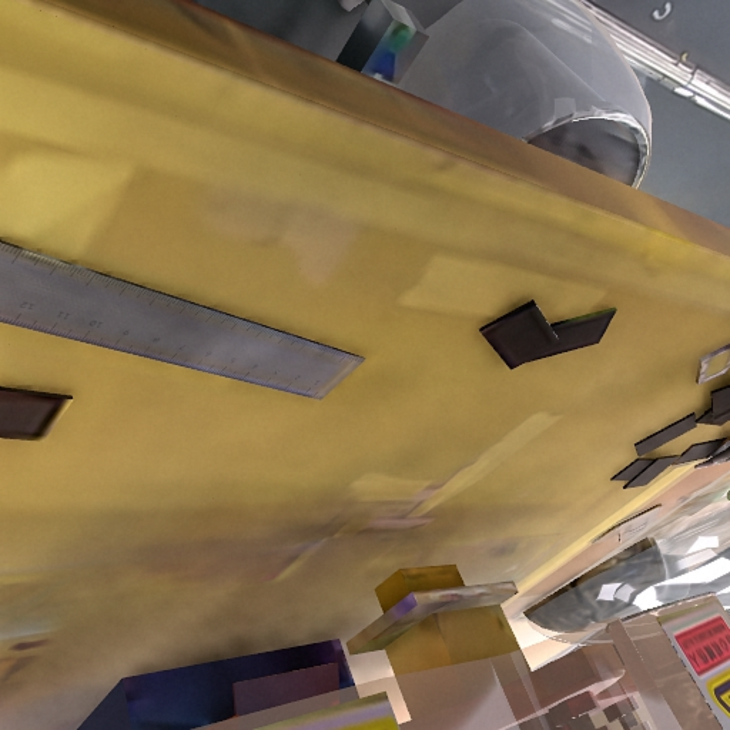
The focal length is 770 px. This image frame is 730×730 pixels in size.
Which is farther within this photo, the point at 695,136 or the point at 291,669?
the point at 695,136

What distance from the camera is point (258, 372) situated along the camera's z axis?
0.266 meters

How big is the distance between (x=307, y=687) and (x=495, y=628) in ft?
0.536

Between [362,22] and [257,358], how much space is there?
830mm

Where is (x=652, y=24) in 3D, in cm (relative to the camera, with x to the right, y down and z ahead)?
(48.1, -56.9, 128.2)

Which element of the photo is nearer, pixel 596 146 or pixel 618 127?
pixel 618 127

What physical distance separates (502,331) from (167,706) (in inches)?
13.16

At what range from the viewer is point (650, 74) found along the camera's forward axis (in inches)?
54.09

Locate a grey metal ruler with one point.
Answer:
(264, 354)

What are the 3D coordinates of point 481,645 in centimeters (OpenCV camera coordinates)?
(5.6, 13.5, 36.9)

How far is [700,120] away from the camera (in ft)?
5.007

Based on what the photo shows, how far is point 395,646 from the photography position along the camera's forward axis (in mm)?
377

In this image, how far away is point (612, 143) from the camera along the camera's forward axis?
114.9cm

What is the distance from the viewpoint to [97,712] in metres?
0.495

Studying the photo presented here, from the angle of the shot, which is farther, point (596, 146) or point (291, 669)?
point (596, 146)

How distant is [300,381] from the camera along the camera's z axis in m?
0.279

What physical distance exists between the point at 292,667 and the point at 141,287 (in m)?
0.402

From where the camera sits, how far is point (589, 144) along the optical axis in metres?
1.203
